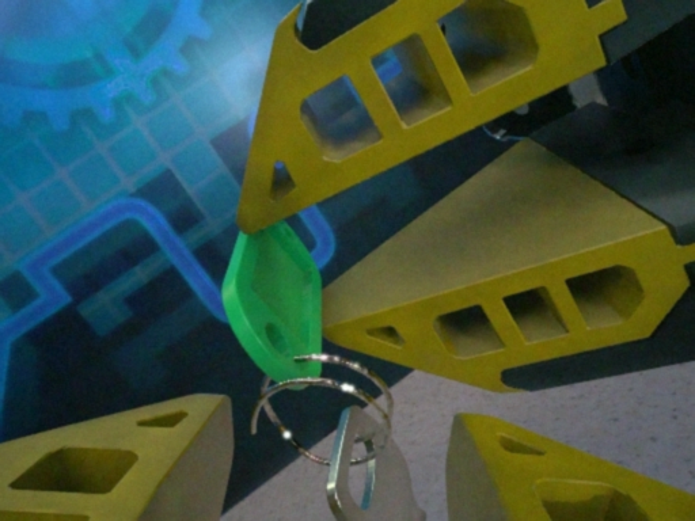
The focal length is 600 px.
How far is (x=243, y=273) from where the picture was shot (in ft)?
0.30

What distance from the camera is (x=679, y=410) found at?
1.210 ft

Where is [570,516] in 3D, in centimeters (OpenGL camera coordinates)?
(2.7, -3.1, -7.2)

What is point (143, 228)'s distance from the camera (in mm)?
513

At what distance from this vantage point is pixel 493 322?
3.91 inches

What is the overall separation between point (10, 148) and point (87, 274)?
0.384 feet

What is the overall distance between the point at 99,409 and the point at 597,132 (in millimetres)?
513

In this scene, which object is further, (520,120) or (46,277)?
(46,277)

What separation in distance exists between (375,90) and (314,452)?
52.9 centimetres

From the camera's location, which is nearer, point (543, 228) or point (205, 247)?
point (543, 228)

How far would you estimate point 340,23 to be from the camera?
0.255 ft

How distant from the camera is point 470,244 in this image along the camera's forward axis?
107mm

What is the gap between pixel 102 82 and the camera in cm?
48.8

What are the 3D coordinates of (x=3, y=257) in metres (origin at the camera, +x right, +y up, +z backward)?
(-0.283, 0.003, -0.489)

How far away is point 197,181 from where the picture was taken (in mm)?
518

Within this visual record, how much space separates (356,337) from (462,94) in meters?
0.05

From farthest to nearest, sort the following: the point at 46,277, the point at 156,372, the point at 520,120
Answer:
1. the point at 156,372
2. the point at 46,277
3. the point at 520,120
